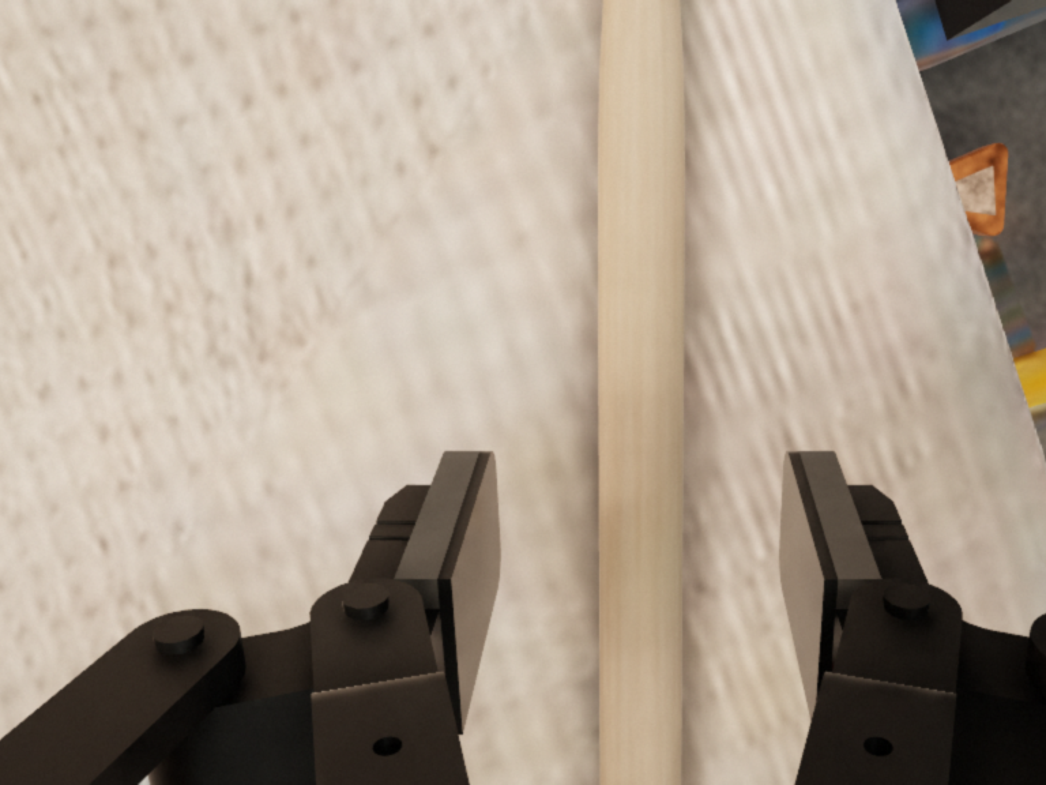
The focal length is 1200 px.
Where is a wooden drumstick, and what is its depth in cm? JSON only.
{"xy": [647, 38], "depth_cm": 22.3}
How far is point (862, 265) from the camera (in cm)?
24.5
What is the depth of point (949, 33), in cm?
60.5
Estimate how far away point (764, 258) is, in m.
0.24
